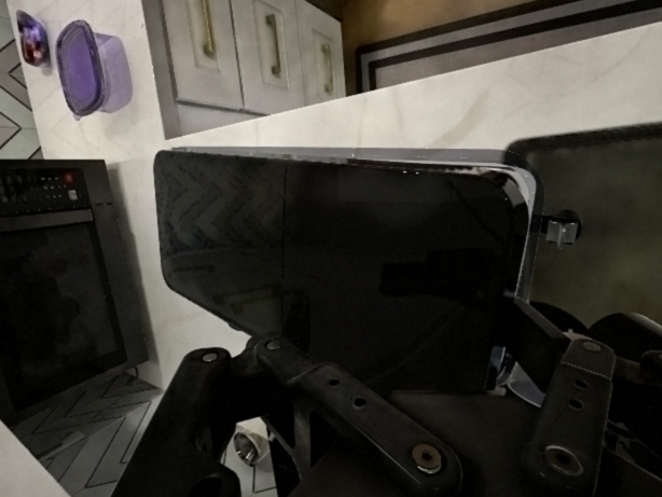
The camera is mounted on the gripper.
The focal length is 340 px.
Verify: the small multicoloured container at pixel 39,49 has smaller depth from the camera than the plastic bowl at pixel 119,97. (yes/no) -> No.
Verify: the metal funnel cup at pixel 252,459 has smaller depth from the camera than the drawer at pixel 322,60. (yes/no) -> Yes.
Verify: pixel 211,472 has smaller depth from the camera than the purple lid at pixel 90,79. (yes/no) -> Yes.
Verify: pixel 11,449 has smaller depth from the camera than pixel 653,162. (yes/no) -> Yes.
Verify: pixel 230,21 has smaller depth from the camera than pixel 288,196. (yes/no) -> No.
